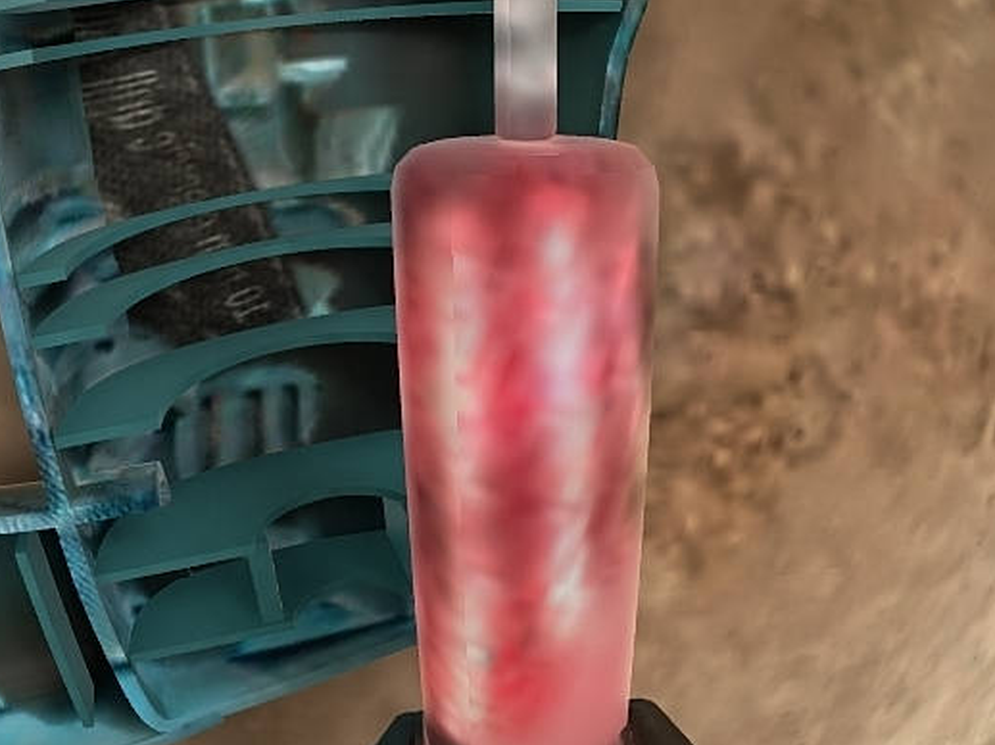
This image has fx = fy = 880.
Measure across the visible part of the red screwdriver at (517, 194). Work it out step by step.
Real size ≈ 2.1 cm
Endpoints: (392, 199), (658, 189)
Size in pixels = √((658 - 392)² + (199 - 189)²) = 266 px
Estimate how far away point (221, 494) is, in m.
0.12
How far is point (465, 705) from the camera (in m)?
0.08
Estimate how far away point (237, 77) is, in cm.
10.2
